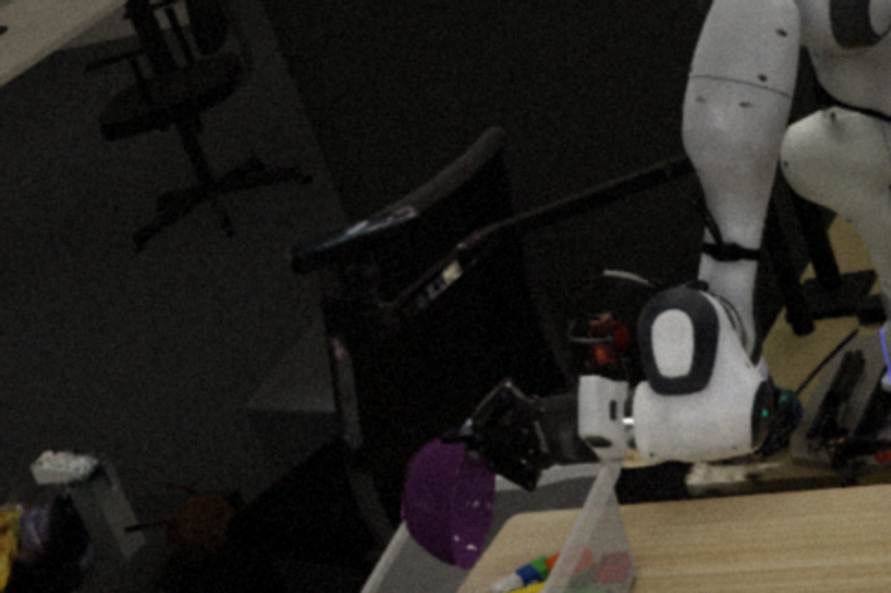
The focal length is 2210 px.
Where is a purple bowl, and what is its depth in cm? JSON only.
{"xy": [440, 527], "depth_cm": 234.3}
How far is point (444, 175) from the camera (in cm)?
350.8
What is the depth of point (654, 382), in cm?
225.0
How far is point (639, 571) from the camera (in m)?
2.551
